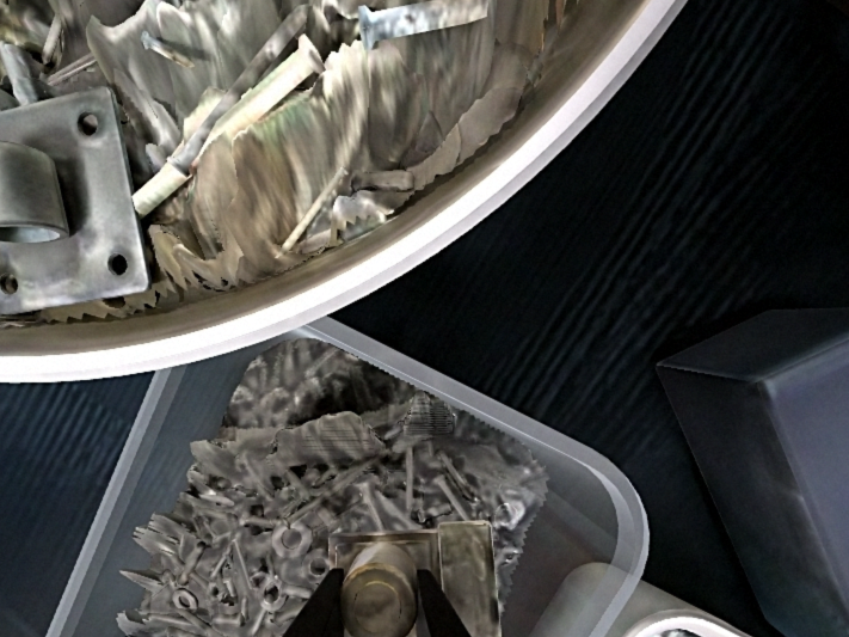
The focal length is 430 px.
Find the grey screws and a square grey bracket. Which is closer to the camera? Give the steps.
Grey screws: pixel (297, 418), depth ≈ 16.8 cm
Square grey bracket: pixel (63, 227), depth ≈ 7.6 cm
Compare the depths: 7.6 < 16.8
Closer: square grey bracket
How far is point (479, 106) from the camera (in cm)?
7.4
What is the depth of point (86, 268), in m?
0.081
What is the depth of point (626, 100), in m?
0.159
